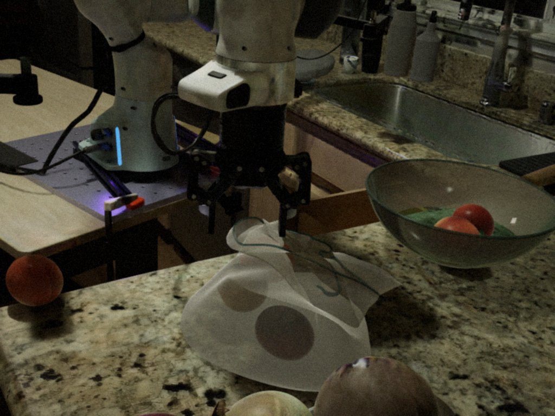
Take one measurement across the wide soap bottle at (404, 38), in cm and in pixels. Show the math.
Real size ≈ 8.5 cm
Endpoints: (388, 35), (414, 40)
Size in pixels = √((414 − 388)² + (40 − 35)²) = 26 px
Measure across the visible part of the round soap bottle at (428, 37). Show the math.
Real size ≈ 21.7 cm
Endpoints: (420, 81), (434, 10)
Size in pixels = √((434 − 420)² + (81 − 10)²) = 72 px
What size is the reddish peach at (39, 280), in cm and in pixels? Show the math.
Real size ≈ 6.6 cm
Endpoints: (5, 280), (63, 280)
Size in pixels = 63 − 5 = 58 px
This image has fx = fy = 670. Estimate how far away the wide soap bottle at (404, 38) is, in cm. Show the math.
Depth = focal length × real size / size in pixels = 670 × 8.5 / 26 = 219.0 cm
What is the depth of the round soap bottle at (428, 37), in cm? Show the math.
Depth = focal length × real size / size in pixels = 670 × 21.7 / 72 = 201.9 cm
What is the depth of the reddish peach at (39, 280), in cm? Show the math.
Depth = focal length × real size / size in pixels = 670 × 6.6 / 58 = 76.2 cm
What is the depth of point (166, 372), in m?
0.72
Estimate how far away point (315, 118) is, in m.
1.71
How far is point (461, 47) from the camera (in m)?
2.09
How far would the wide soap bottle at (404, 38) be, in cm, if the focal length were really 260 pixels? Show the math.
Depth = focal length × real size / size in pixels = 260 × 8.5 / 26 = 85.0 cm
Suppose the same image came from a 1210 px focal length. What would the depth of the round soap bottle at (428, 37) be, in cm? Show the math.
Depth = focal length × real size / size in pixels = 1210 × 21.7 / 72 = 364.7 cm
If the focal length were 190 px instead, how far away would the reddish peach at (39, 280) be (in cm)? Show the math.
Depth = focal length × real size / size in pixels = 190 × 6.6 / 58 = 21.6 cm
